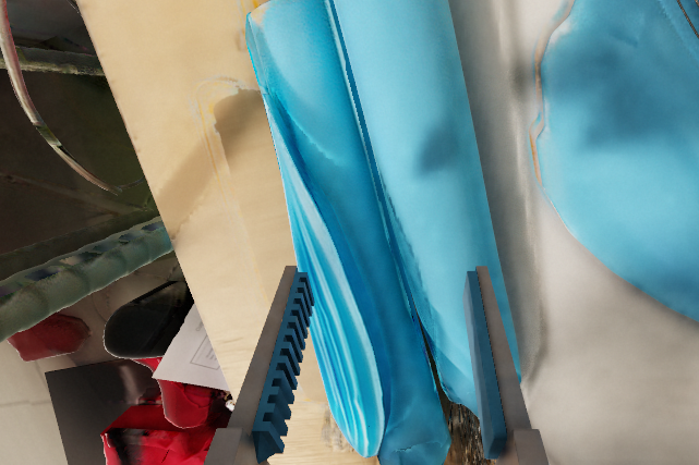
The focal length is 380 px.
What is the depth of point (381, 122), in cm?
16.2
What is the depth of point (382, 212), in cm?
18.2
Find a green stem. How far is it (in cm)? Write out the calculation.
Position in the image: (77, 274)
Edges: (57, 256), (81, 299)
Span in the image = sqrt((81 - 57)**2 + (299 - 256)**2) = 49 px
Actual span ~ 2.5 cm
Distance = focal length * actual span / span in the image = 380 * 2.5 / 49 = 19.4 cm
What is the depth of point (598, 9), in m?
0.159
